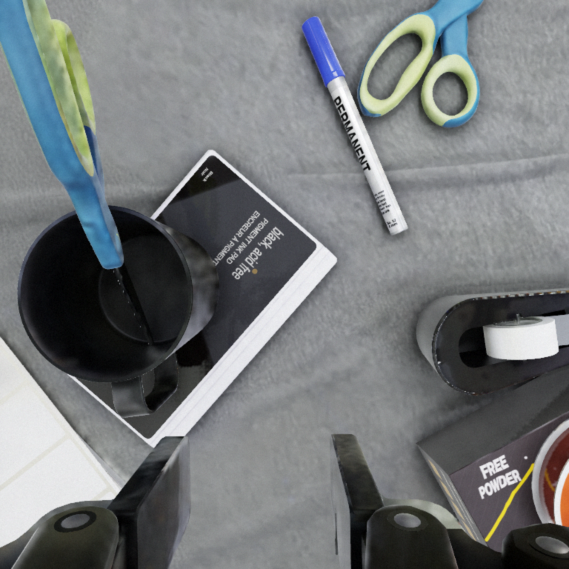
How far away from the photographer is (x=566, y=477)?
24.1cm

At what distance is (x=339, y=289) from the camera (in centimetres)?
32.2

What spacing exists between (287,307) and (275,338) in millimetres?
30

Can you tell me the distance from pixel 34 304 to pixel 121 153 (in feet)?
0.504

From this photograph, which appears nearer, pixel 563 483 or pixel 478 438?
pixel 563 483

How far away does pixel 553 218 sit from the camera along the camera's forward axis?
1.055 feet

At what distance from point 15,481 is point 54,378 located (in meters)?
0.081

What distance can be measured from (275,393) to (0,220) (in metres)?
0.245

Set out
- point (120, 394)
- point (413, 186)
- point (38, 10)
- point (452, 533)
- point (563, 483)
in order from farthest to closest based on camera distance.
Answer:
1. point (413, 186)
2. point (563, 483)
3. point (120, 394)
4. point (38, 10)
5. point (452, 533)

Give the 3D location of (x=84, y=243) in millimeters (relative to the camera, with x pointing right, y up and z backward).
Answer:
(-111, 23, -236)

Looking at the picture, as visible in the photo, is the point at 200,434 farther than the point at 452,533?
Yes

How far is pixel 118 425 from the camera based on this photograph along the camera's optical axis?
325 millimetres

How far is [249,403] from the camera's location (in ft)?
1.060

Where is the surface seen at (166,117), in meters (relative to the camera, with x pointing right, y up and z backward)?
(-0.088, 0.125, -0.319)

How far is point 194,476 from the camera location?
0.325 meters

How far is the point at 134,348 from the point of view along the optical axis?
25.9 centimetres

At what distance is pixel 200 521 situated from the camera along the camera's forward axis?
12.86 inches
